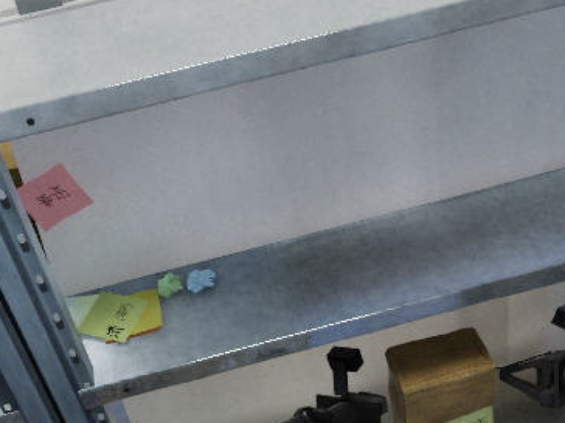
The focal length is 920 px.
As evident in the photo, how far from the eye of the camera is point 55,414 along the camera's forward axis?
1154 mm

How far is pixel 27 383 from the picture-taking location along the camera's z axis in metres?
1.090

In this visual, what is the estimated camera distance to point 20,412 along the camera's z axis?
1.118 metres

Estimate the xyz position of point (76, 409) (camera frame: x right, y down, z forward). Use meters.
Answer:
(-0.253, 0.245, 1.132)

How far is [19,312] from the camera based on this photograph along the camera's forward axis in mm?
1027

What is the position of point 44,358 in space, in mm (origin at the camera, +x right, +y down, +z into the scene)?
(-277, 172, 1073)

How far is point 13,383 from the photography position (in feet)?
3.563

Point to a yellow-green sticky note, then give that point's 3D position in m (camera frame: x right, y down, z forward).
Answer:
[115, 324], at (-0.216, 0.147, 1.192)

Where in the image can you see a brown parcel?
(440, 386)

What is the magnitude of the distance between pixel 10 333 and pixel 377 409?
491 millimetres

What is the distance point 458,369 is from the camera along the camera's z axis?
1.289 m

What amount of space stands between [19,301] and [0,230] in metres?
0.098

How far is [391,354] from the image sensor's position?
4.373 ft

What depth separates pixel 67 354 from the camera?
42.74 inches
